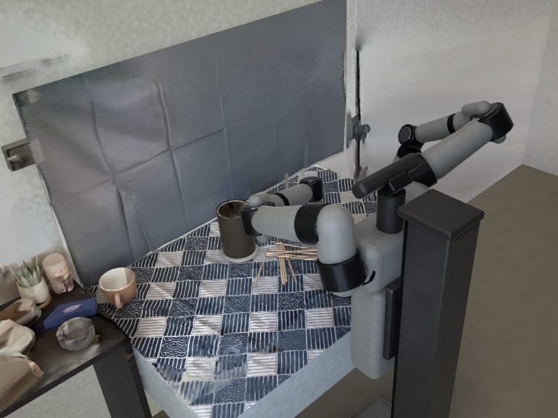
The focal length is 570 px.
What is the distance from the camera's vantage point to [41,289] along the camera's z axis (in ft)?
5.096

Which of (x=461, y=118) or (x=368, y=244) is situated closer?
(x=368, y=244)

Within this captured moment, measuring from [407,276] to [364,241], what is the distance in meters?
0.116

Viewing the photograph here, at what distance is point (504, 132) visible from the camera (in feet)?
4.492

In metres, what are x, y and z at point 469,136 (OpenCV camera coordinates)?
(0.453, -0.172, 1.361)

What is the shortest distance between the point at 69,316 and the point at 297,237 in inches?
28.23

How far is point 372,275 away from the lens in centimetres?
122.1

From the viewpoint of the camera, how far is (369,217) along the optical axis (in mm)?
1287

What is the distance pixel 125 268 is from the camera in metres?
1.699

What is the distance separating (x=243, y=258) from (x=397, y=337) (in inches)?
24.78

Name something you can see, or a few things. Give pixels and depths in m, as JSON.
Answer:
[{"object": "round grey bowl", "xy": [70, 332], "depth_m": 1.474}, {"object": "pink cylindrical container", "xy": [59, 263], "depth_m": 1.571}, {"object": "potted plant", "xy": [30, 281], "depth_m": 1.518}, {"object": "brown mug", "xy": [120, 291], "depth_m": 1.624}]

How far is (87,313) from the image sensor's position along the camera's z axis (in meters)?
1.537

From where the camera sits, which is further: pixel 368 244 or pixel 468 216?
pixel 368 244

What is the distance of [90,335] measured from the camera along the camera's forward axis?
4.715 feet

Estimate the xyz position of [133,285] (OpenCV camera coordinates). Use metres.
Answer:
(-0.421, 0.221, 1.655)

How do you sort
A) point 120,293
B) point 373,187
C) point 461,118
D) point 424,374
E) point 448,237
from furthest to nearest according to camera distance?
point 120,293, point 461,118, point 424,374, point 373,187, point 448,237

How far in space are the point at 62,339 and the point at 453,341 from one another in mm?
935

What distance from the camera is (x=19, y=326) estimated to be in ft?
4.589
